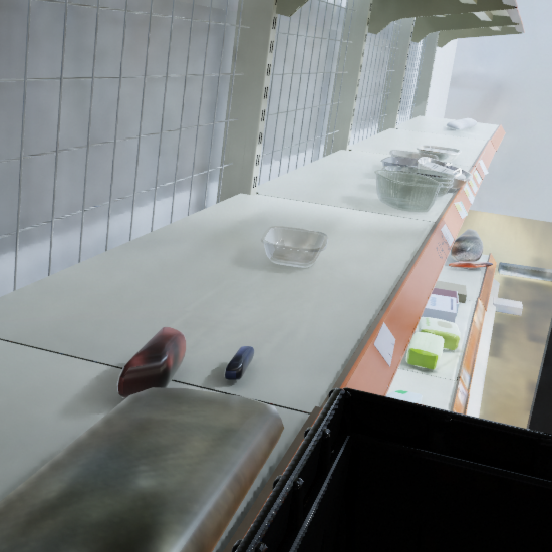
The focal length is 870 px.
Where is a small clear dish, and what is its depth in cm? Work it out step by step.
Position in the image: (280, 237)
Endpoints: (262, 242), (321, 251)
Size in pixels = √((321 - 262)² + (251 - 242)²) = 60 px
Actual size ≈ 6.3 cm
Distance = focal length × actual size / size in pixels = 870 × 6.3 / 60 = 91.3 cm
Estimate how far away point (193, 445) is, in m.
0.419
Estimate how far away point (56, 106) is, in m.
0.866
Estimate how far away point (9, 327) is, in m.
0.655
